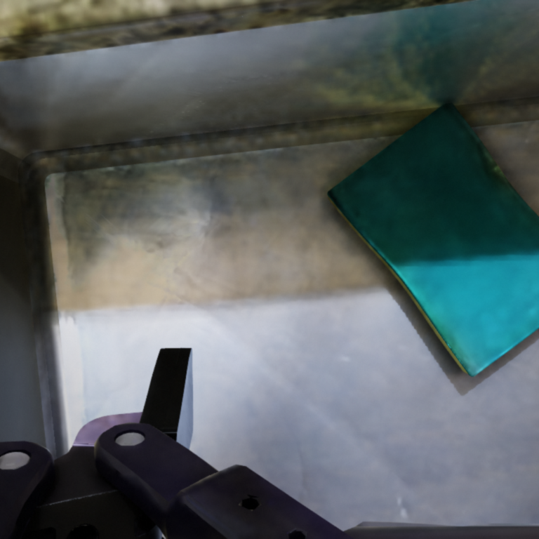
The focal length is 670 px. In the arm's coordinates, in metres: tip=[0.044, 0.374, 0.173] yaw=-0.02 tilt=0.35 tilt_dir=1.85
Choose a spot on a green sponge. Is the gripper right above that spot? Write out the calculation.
Green sponge: at (485, 276)
Spot straight below the gripper: (338, 329)
Gap right in the picture ≈ 0.069 m
Gap up in the picture ≈ 0.027 m
Picture right, in the arm's axes = (cos(yaw), sin(yaw)) = (cos(-0.02), sin(-0.02)) = (1.000, -0.020)
Picture up, in the arm's axes = (-sin(yaw), cos(yaw)) = (0.020, 1.000)
Move = gap right × picture right + gap up × picture up = 0.069 × (1.000, -0.020) + 0.027 × (0.020, 1.000) = (0.070, 0.026) m
Target = tip + move = (0.044, 0.374) + (0.070, 0.026) = (0.114, 0.400) m
Length of the move = √(0.070² + 0.026²) = 0.075 m
Lined up (within 0.02 m)? 0.075 ≥ 0.02, so no
